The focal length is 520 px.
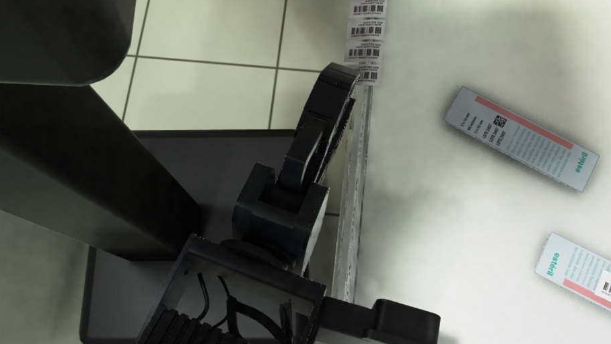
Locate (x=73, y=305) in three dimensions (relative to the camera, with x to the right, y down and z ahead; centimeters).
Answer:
(-61.6, 35.5, 135.7)

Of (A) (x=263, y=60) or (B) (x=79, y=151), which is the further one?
(A) (x=263, y=60)

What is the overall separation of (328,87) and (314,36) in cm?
138.4

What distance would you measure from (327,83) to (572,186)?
8.35 inches

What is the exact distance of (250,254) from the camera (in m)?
0.336

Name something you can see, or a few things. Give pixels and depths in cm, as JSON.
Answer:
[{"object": "barcode label", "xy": [373, 29], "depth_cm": 46.6}]

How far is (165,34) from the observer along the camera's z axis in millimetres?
1734

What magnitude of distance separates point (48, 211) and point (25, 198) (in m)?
0.075

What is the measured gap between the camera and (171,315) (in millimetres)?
315

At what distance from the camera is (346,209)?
101.7 centimetres

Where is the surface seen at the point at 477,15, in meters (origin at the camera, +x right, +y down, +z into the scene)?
(0.155, -0.141, 0.471)

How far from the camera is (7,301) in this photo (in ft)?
3.515

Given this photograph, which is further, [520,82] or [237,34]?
[237,34]

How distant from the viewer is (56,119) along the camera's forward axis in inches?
23.30

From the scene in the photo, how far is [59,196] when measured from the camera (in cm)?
67.9

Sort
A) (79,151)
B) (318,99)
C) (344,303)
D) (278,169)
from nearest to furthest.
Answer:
(344,303)
(318,99)
(79,151)
(278,169)

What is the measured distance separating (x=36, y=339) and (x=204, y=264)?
3.510 feet

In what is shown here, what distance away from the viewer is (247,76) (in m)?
1.681
